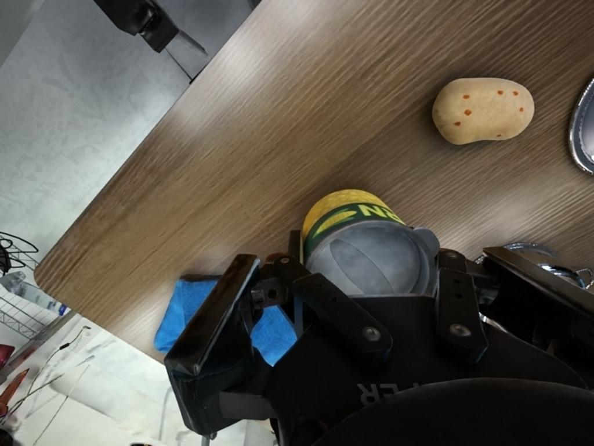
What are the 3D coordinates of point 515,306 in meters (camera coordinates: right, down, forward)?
(0.089, 0.034, 0.100)

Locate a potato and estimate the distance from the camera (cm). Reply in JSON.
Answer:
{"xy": [477, 110], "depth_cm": 14.3}

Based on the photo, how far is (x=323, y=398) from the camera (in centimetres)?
6.1

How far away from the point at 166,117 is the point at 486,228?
0.869ft

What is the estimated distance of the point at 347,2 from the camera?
14.5 cm

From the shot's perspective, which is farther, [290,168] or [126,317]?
[126,317]

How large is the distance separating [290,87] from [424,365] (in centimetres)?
16.5

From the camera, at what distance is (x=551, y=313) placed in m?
0.086

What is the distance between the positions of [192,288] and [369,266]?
0.147m

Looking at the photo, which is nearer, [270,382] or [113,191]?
[270,382]

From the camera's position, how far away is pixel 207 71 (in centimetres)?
15.9

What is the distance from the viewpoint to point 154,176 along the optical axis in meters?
0.187

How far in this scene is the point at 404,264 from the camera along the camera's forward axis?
0.414ft

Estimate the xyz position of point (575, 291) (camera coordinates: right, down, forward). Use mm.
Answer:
(97, 24, 85)

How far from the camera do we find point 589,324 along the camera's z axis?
0.249 feet

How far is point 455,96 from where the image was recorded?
0.474ft

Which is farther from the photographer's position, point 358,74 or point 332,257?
point 358,74

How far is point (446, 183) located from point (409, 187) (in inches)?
1.14
